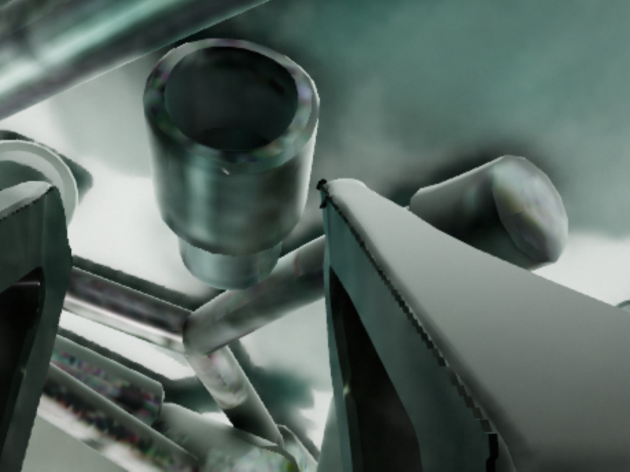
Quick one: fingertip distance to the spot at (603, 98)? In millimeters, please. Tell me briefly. My estimate: 59 mm.
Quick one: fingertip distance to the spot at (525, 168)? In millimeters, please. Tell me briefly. My estimate: 49 mm.
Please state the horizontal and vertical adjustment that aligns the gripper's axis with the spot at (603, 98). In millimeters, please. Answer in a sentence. The gripper should go 56 mm right and 16 mm up.
